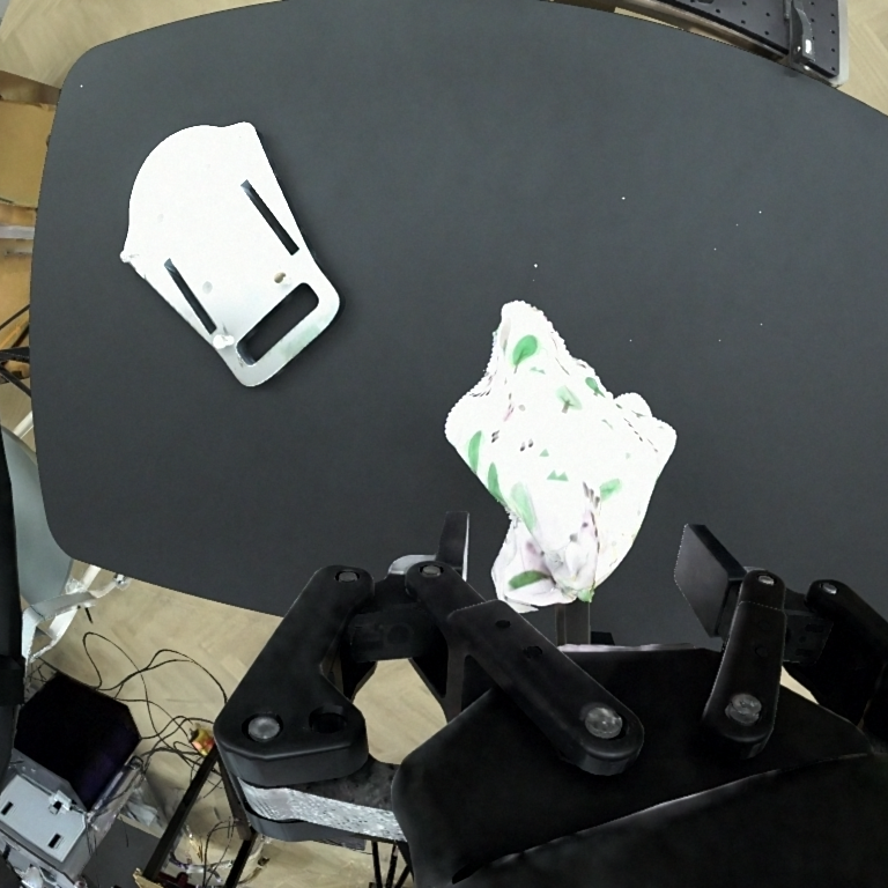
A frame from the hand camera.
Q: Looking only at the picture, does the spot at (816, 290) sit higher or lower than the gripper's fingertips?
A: higher
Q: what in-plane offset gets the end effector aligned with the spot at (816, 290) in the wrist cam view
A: right by 309 mm, up by 117 mm
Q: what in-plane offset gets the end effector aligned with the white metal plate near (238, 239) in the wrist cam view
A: left by 262 mm, up by 152 mm
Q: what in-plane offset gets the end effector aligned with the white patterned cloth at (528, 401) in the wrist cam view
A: left by 14 mm, up by 39 mm
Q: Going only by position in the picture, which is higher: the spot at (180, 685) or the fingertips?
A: the fingertips
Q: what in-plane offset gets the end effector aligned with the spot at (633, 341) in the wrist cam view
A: right by 102 mm, up by 50 mm
